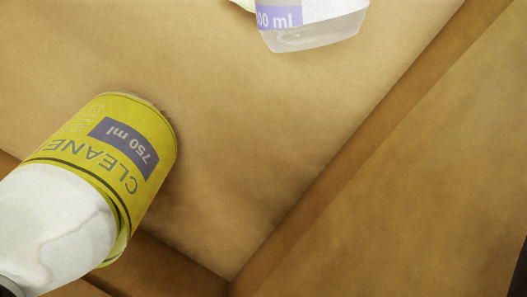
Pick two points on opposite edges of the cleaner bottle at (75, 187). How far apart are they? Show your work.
Actual size ≈ 8.4 cm
Opposite edges: (39, 146), (126, 245)
Size in the image = sqrt((126 - 39)^2 + (245 - 146)^2) = 132 px
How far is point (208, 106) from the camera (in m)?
0.38
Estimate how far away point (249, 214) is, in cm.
42.1
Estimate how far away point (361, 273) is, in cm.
22.4
